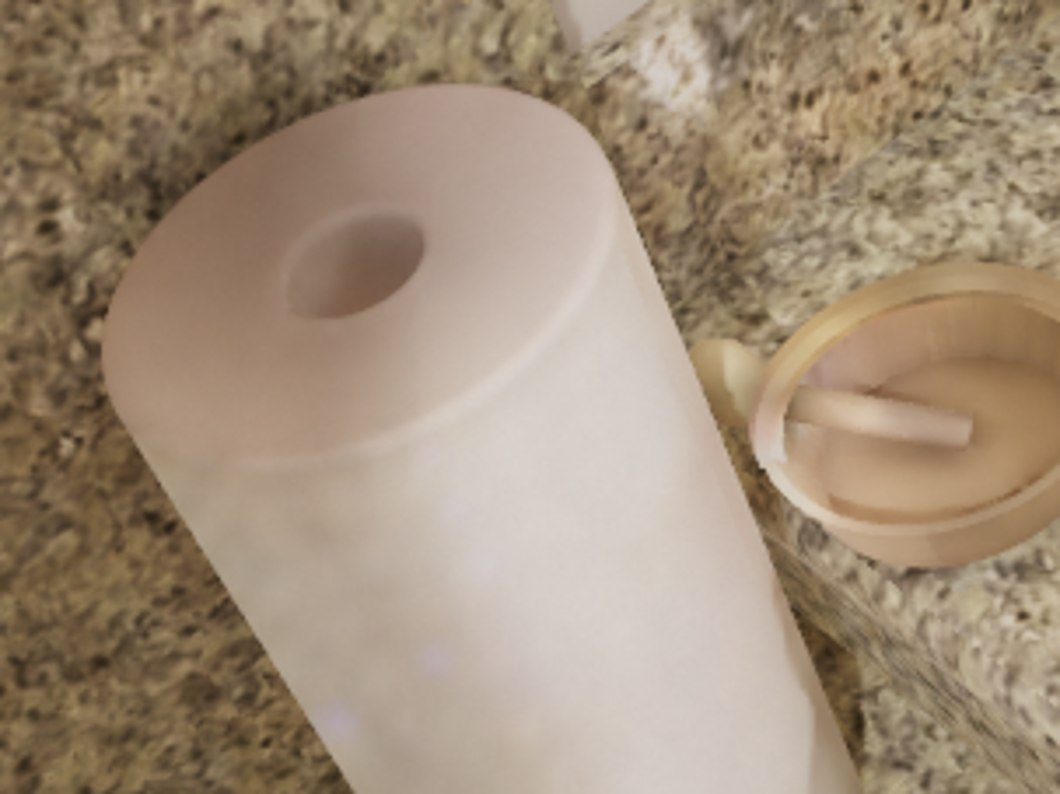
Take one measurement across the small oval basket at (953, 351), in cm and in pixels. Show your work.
True span ≈ 9.3 cm
Edges: (839, 301), (1056, 517)
Span in pixels = √((1056 - 839)² + (517 - 301)²) = 306 px
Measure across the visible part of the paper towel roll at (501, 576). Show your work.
True span ≈ 14.2 cm
Edges: (300, 702), (720, 440)
Span in pixels = √((720 - 300)² + (702 - 440)²) = 495 px
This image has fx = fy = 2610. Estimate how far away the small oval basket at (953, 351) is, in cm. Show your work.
Distance = focal length × true span / span in pixels = 2610 × 9.3 / 306 = 79.3 cm
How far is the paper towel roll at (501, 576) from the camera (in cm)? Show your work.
Distance = focal length × true span / span in pixels = 2610 × 14.2 / 495 = 74.9 cm
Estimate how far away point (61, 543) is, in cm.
81.1
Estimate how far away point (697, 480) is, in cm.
73.5
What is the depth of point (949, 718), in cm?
88.7
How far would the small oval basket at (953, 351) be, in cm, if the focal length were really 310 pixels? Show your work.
Distance = focal length × true span / span in pixels = 310 × 9.3 / 306 = 9.4 cm
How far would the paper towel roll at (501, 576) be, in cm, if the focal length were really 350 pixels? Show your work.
Distance = focal length × true span / span in pixels = 350 × 14.2 / 495 = 10.0 cm
